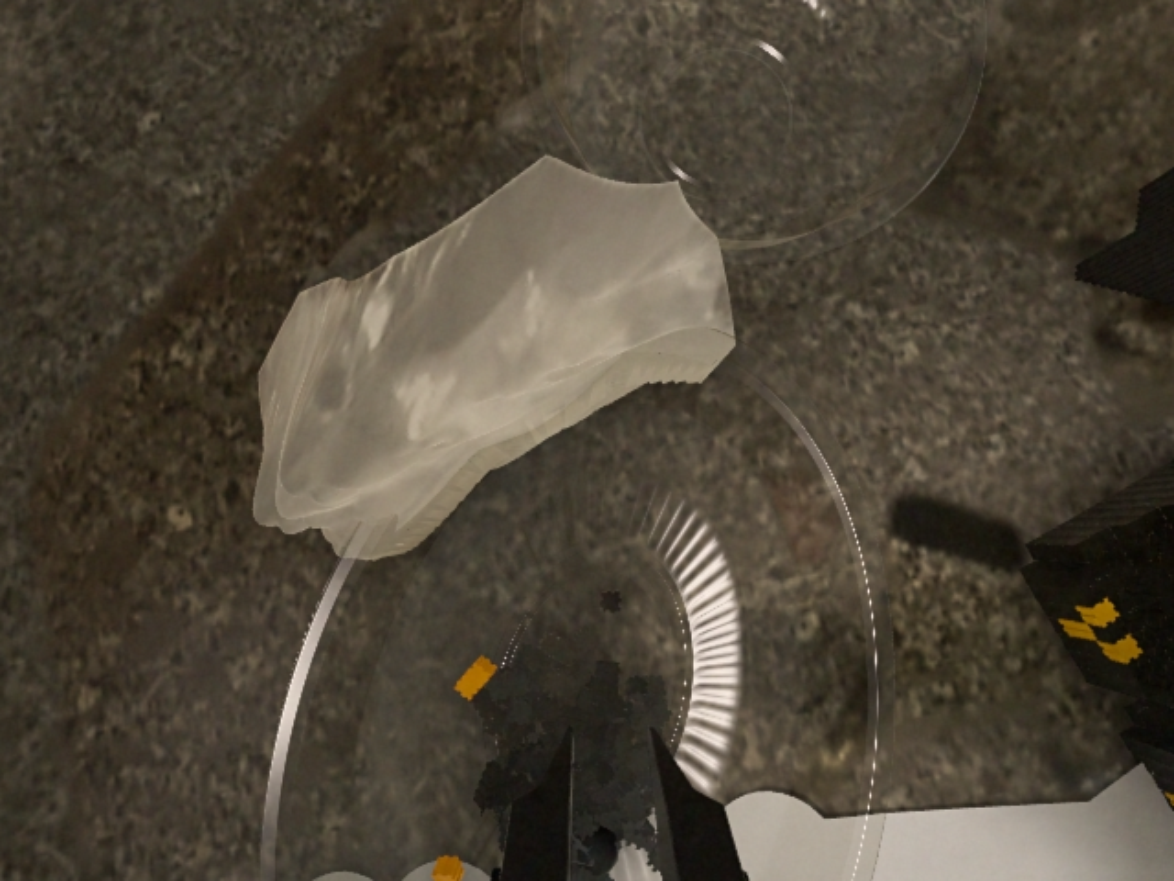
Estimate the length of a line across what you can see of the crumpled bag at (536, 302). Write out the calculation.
Actual size ≈ 15.0 cm
Edge pixels: (260, 463), (693, 211)
Size in pixels = √((693 − 260)² + (463 − 211)²) = 501 px
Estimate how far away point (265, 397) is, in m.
0.228
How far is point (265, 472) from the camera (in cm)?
18.2
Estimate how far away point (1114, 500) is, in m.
0.225
